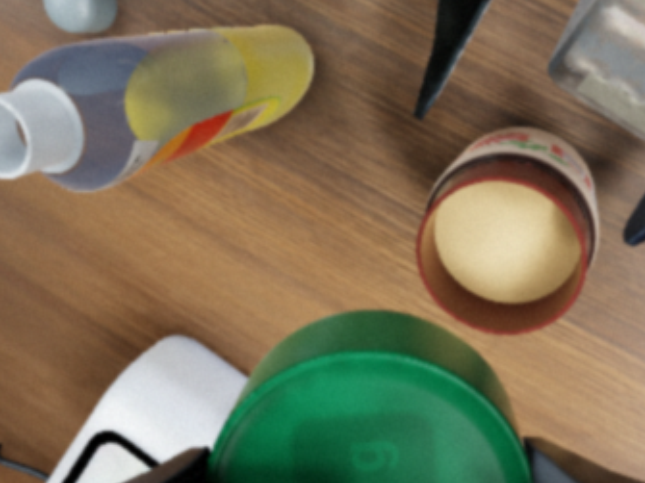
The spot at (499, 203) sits 23.2 centimetres from the camera.
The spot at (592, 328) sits 29.6 centimetres from the camera.
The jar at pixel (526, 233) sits 23.2 centimetres from the camera.
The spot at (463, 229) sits 24.2 centimetres from the camera.
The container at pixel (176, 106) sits 20.6 centimetres from the camera.
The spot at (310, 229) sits 33.7 centimetres from the camera.
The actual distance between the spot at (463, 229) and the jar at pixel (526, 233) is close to 2.4 centimetres.
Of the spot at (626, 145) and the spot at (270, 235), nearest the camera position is the spot at (626, 145).
